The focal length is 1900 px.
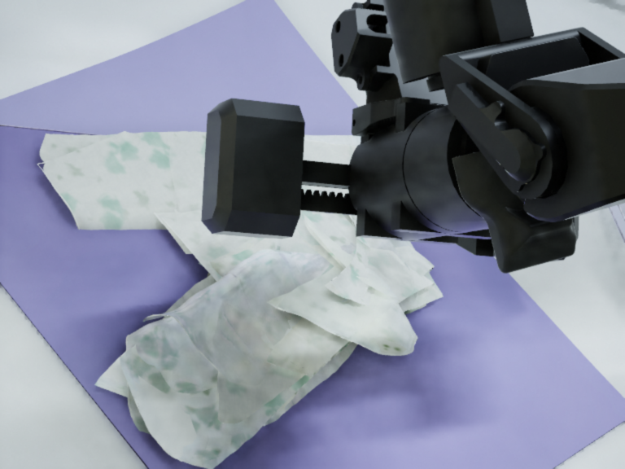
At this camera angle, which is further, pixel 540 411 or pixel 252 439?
pixel 540 411

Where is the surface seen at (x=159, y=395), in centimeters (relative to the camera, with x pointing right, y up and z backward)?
(-7.4, -7.8, -91.9)

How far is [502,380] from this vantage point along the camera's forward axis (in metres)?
1.01

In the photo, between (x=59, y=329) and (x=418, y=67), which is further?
(x=59, y=329)

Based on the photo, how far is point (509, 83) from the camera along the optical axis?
2.535 ft

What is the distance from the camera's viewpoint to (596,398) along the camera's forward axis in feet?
3.34

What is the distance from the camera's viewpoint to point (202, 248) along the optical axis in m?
0.98

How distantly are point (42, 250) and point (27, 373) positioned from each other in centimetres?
7.4

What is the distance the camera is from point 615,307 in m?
1.07

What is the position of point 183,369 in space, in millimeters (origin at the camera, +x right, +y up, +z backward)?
(-63, -66, -933)

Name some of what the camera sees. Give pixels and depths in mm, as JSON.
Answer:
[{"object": "cloth", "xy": [298, 304], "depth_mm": 973}]

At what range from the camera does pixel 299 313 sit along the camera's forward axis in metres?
0.97

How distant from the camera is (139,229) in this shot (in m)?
0.99

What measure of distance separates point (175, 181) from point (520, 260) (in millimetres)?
265

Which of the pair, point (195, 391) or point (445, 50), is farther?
point (195, 391)

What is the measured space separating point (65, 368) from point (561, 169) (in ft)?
0.98

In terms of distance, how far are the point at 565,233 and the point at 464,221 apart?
0.05 meters

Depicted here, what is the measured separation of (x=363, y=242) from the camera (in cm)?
101.6
